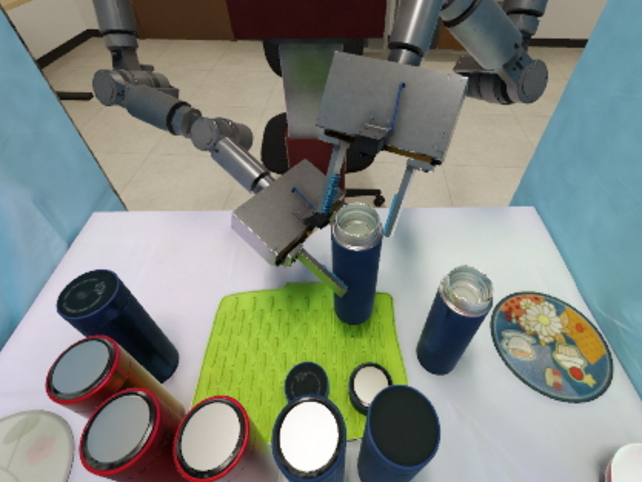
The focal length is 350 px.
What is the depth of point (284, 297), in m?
0.621
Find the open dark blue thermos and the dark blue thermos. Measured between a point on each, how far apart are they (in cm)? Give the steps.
Open dark blue thermos: at (454, 313), depth ≈ 40.4 cm
Dark blue thermos: at (354, 248), depth ≈ 39.6 cm
Difference in the image plane ≈ 14.0 cm
Depth difference = 40.4 − 39.6 = 0.8 cm
Distance = √(difference in the image plane² + depth difference²) = √(14.0² + 0.8²) = 14.0 cm
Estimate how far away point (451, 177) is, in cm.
198.2
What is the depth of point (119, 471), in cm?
27.4
